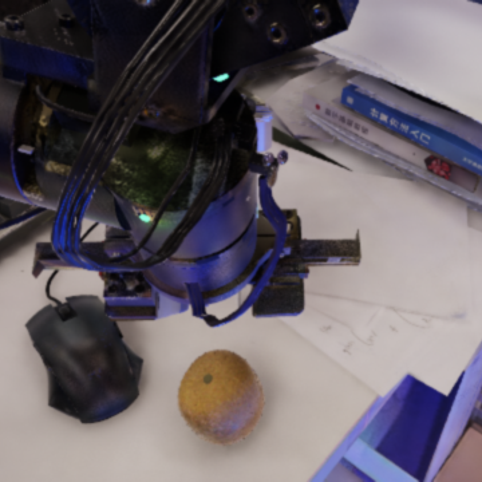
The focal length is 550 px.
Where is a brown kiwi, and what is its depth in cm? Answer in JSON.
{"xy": [206, 384], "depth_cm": 34.0}
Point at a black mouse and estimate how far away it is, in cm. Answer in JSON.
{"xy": [93, 376], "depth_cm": 38.2}
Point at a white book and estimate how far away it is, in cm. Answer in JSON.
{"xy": [326, 94], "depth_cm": 69.5}
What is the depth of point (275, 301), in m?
0.30
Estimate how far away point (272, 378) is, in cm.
42.3
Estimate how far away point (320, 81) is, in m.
0.78
